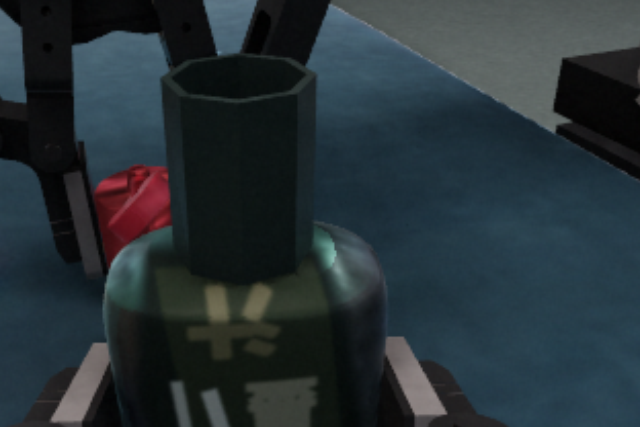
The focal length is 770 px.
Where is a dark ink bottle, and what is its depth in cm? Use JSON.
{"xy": [257, 362], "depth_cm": 12.3}
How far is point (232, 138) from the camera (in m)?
0.109
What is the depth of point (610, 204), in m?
0.291
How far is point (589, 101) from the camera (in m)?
0.357
